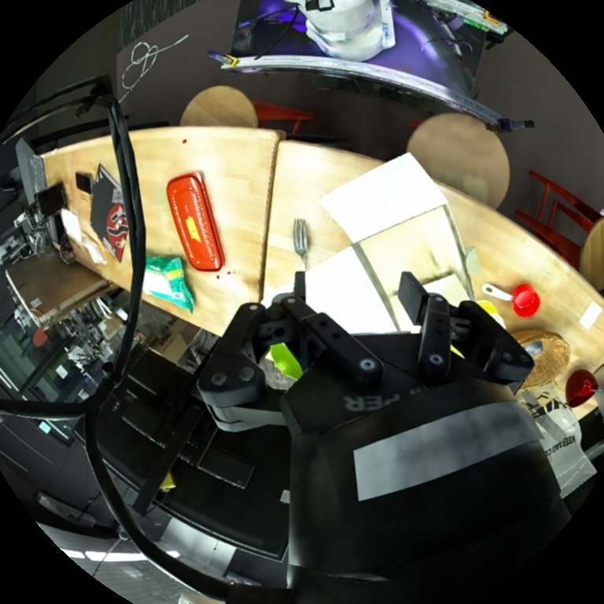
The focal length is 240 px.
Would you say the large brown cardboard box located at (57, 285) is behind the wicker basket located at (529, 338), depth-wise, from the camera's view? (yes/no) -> Yes
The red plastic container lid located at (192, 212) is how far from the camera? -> Depth: 452 millimetres.
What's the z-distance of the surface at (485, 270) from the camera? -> I'd say 345 millimetres.
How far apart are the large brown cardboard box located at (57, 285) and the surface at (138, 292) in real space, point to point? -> Estimated: 1196 millimetres.
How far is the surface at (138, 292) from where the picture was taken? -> About 81 millimetres from the camera.
